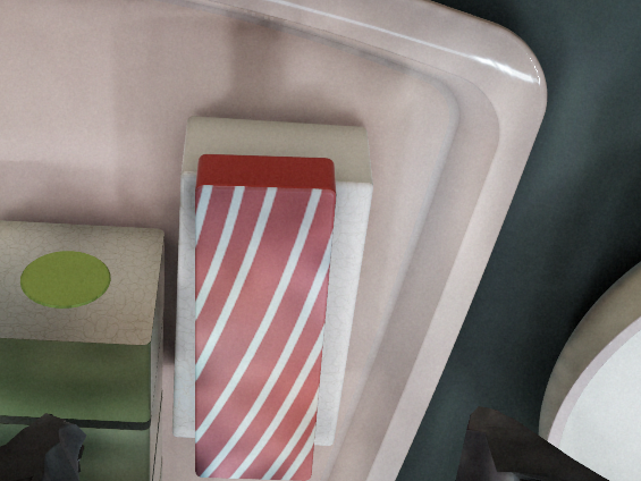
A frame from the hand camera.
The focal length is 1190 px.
**Question:** What's the sideways correction so the jaws line up with the green sushi slice near (94, 321) (millimeters)? Return JSON. Use signs: + is right.
**Answer:** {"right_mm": -34}

**Question:** Is the spot at (363, 137) less than 29 mm from the gripper's fingertips? Return JSON.
**Answer:** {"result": false}

**Question:** How far away from the viewer does the green sushi slice near (94, 321) sit (millimeters)? Return JSON.
**Answer:** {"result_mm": 233}

**Question:** vertical offset, wrist-cam image, gripper line to the green sushi slice near (94, 321)
[millimeters] Return JSON. Use signs: + is up.
**Answer:** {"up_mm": 6}

